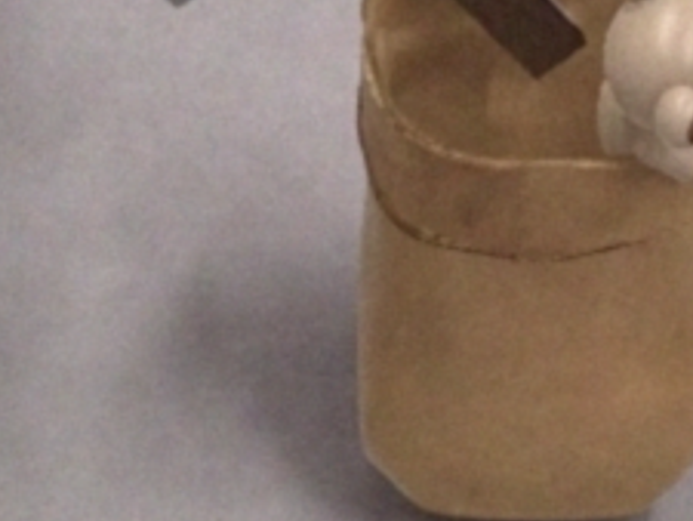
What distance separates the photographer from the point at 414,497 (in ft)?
1.74

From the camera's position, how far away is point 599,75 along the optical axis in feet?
1.83

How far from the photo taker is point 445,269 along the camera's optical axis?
0.50 metres

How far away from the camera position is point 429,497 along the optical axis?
1.731 ft

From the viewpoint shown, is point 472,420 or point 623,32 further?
point 472,420

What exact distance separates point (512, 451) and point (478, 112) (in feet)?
0.25

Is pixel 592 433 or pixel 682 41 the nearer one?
pixel 682 41

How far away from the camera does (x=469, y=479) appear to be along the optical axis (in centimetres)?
52.2

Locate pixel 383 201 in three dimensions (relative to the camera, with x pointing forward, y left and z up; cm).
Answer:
(50.7, -0.6, 1.0)

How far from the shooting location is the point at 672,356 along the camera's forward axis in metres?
0.51

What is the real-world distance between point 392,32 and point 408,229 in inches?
2.09

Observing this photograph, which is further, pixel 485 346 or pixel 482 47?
pixel 482 47

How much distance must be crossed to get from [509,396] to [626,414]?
0.068 feet

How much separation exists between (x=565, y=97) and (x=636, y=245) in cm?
6.9

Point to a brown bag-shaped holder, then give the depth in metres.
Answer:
(472, 164), 0.488 metres

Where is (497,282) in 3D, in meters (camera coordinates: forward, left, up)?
(0.501, -0.025, -0.004)

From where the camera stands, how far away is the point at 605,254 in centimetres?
49.9

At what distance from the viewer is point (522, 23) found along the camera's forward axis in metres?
0.54
